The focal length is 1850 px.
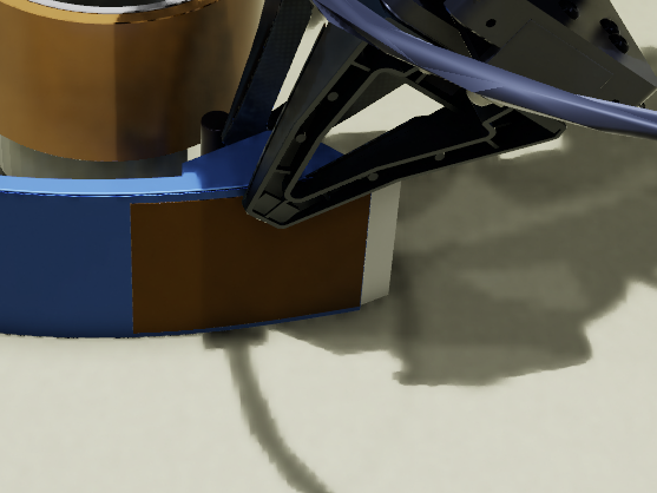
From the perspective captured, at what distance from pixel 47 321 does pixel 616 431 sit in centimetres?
15.8

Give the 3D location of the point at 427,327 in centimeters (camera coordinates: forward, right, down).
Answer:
(52.5, 2.8, 2.3)

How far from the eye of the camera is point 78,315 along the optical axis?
50.7 centimetres

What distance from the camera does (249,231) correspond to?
49.3 cm

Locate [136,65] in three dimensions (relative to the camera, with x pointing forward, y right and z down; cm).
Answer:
(50.1, -5.2, -4.9)

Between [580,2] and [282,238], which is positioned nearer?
[580,2]

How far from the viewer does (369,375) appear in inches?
20.09

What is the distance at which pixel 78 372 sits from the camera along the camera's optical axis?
0.505 meters

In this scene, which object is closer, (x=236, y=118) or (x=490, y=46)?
(x=490, y=46)

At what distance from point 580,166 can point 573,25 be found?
0.159 m

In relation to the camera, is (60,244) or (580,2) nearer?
(580,2)

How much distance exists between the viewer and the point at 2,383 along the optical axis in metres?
0.501

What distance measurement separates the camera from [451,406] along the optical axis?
19.84 inches

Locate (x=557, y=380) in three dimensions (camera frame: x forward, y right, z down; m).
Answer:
(0.513, 0.064, 0.037)

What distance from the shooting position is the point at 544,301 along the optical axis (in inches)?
21.04

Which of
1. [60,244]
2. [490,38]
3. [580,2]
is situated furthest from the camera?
[60,244]

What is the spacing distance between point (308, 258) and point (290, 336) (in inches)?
1.03

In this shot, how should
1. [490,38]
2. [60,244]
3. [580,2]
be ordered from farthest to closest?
[60,244]
[580,2]
[490,38]

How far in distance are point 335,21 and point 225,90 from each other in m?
0.166

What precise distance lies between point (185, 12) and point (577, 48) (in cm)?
12.2

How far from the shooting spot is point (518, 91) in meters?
0.344

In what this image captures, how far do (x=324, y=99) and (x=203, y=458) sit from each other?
0.101 metres

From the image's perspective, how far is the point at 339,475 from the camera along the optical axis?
48.5cm
